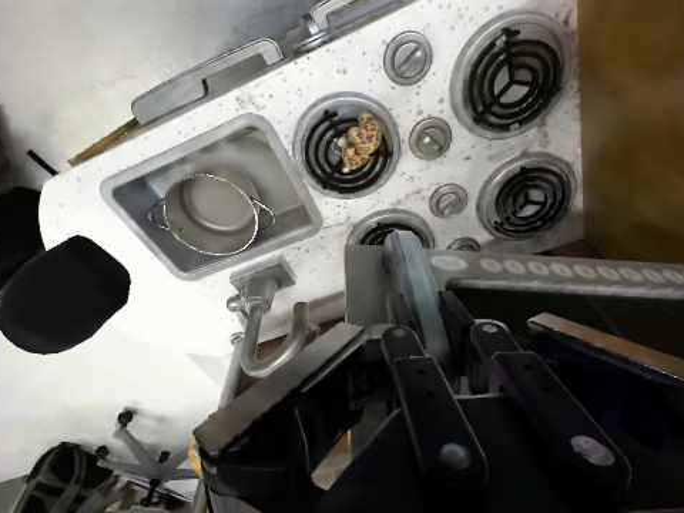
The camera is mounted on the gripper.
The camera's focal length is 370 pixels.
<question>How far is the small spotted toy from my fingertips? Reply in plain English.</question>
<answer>Measured from the fingertips, the small spotted toy is 27.3cm away.</answer>
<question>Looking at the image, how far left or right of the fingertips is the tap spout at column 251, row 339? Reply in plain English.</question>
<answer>The off-center distance of the tap spout from the gripper centerline is 15.5cm to the left.</answer>
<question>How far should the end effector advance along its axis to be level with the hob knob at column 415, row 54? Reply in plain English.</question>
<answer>Along the gripper's pointing direction, the hob knob at column 415, row 54 lies ahead of the fingertips by 26.9cm.</answer>
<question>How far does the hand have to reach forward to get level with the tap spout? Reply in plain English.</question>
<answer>Looking down the gripper's axis, the fingertips are behind the tap spout by 26.3cm.</answer>
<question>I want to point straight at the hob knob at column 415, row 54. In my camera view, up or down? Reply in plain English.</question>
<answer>To line up on the hob knob at column 415, row 54, the camera view shows the gripper should go up.</answer>
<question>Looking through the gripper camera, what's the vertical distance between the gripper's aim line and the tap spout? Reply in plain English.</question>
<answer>Aligning the fingers with the tap spout, as seen in the wrist camera, takes a vertical move of 15.9cm down.</answer>
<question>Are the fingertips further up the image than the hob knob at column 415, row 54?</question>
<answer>No.</answer>
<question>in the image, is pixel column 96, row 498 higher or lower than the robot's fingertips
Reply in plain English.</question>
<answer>In the image, pixel column 96, row 498 appears lower than the robot's fingertips.</answer>
